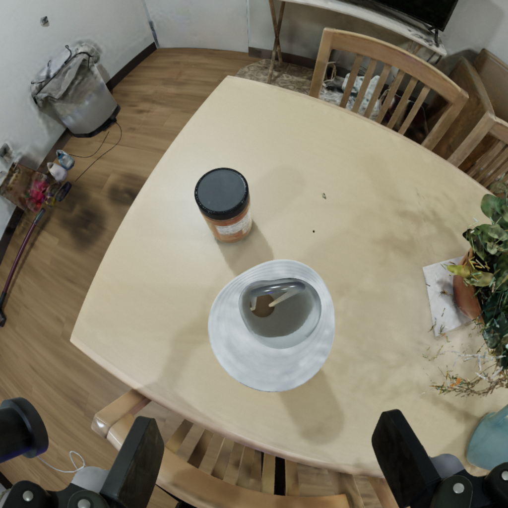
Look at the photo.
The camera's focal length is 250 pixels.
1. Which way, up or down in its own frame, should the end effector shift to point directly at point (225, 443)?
down
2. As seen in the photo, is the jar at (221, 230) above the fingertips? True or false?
true
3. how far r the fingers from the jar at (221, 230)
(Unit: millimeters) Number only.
307
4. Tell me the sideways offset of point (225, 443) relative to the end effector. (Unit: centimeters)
left by 6
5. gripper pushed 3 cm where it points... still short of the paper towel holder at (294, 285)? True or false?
true
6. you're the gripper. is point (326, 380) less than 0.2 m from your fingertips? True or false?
false
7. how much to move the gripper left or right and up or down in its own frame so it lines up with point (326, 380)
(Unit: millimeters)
right by 115 / down by 200
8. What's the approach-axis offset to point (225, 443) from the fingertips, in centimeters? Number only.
24
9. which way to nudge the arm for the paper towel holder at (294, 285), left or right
right
